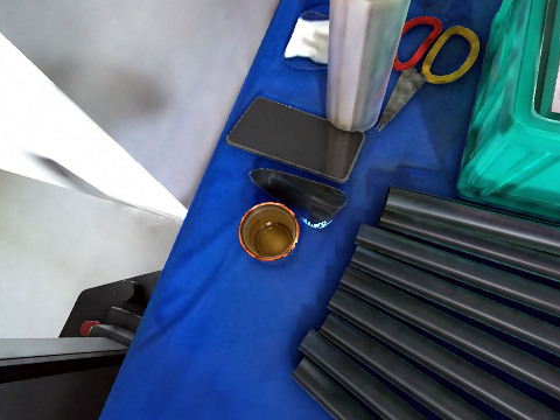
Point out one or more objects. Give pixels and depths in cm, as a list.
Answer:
- black phone (305, 153): 40.7 cm
- silver bottle (361, 72): 31.9 cm
- green plastic crate (505, 144): 27.6 cm
- dark tube (445, 366): 29.6 cm

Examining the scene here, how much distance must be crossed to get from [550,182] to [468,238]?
3.16 inches

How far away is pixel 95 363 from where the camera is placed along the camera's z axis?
527 millimetres

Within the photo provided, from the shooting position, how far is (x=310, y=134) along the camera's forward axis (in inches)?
16.35

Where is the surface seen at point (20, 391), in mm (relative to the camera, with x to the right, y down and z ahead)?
(-335, 233, 393)

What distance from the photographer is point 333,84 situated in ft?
1.164

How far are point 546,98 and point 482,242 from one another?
5.32 inches

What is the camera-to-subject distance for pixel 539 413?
10.88 inches

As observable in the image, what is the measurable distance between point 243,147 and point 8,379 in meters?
0.411

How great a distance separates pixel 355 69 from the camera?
31.6 centimetres

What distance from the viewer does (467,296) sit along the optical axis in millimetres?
314

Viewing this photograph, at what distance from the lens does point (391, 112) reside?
1.361 ft

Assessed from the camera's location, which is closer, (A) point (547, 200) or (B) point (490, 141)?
(B) point (490, 141)

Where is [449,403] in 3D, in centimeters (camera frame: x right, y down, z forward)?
(14.4, 16.5, 28.5)

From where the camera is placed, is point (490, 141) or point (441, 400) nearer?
point (441, 400)

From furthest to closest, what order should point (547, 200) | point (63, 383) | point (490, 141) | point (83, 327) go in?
1. point (83, 327)
2. point (63, 383)
3. point (547, 200)
4. point (490, 141)

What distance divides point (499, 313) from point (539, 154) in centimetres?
14.3

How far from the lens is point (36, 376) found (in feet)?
1.363
